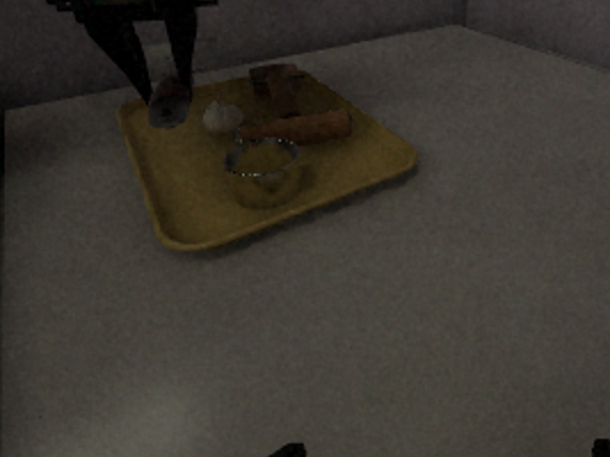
> Say the depth of the round ring cutter seen at (275,156).
Approximately 0.403 m.
> What's nearer the camera in this picture, pixel (314,177) or pixel (60,145)?
Pixel (314,177) is nearer the lens.
> From the camera, how far is pixel (517,69)?
I'd say 0.544 m.
